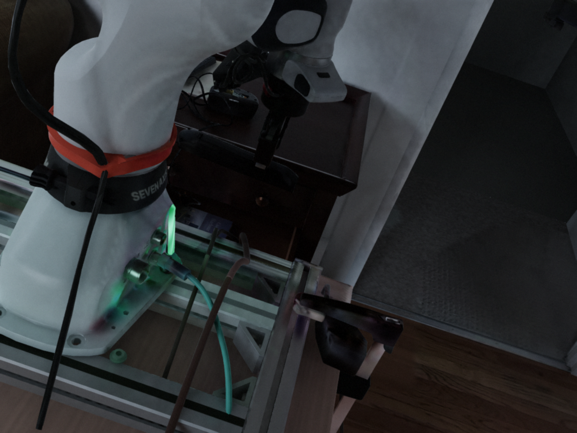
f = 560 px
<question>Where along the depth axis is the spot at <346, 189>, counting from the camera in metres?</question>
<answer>1.036</answer>
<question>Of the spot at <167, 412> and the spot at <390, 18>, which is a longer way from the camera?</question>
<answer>spot at <390, 18></answer>
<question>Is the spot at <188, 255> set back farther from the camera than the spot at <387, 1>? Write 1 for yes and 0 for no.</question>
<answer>0</answer>
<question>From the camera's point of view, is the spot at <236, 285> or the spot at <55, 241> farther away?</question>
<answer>spot at <236, 285></answer>
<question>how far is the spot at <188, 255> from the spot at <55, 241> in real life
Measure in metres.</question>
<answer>0.199</answer>
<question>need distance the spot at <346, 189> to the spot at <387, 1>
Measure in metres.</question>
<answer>0.506</answer>
